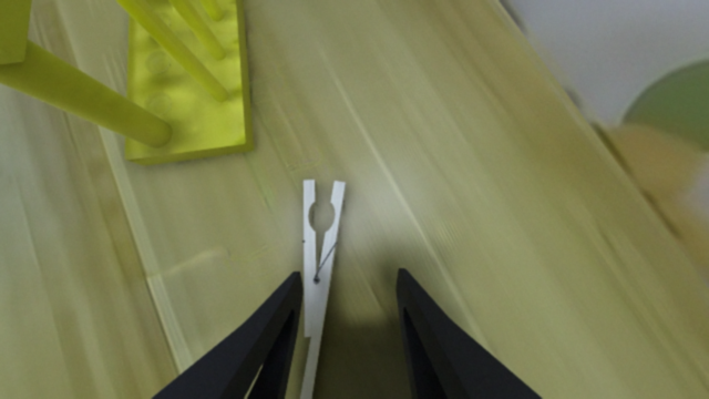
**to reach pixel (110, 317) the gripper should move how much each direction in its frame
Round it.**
Left by 15 centimeters / down by 5 centimeters / forward by 1 centimeter.

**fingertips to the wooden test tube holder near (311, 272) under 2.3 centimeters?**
No.

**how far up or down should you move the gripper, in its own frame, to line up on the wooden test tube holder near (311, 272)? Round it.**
The gripper's vertical error to the wooden test tube holder near (311, 272), expressed in its own frame, is 2 centimeters down.

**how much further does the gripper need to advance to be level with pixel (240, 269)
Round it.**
Around 3 centimeters.

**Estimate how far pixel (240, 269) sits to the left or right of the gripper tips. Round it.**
Left by 7 centimeters.

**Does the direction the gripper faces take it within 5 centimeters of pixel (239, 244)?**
No.

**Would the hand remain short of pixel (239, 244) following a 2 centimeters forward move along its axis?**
Yes.

